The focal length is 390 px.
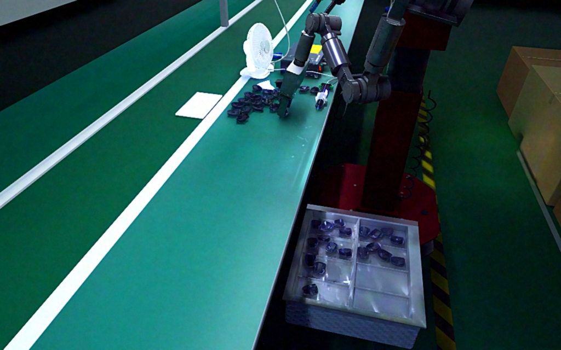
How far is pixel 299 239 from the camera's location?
1.231 meters

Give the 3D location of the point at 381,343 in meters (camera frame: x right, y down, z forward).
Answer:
(0.288, 0.481, 1.103)

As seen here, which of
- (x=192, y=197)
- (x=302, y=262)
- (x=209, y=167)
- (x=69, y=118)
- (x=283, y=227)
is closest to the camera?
(x=283, y=227)

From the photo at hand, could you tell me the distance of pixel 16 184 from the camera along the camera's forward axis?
100.2 centimetres

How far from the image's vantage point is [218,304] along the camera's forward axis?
0.723m

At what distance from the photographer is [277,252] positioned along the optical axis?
0.828 metres

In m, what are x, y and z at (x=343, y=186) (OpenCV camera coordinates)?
(0.287, 0.051, 1.750)

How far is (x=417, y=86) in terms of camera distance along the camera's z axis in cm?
128.0

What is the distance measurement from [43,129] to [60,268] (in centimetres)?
63.3

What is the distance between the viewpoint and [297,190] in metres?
1.002

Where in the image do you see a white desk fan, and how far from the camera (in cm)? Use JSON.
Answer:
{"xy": [259, 56], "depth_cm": 153.6}

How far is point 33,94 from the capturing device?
1.437 m

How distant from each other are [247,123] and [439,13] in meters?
0.650

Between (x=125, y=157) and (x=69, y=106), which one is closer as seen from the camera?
(x=125, y=157)

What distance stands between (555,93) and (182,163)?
2260 millimetres

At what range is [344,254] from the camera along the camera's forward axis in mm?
1211

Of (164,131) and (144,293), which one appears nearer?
(144,293)

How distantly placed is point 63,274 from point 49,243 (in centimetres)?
11.1
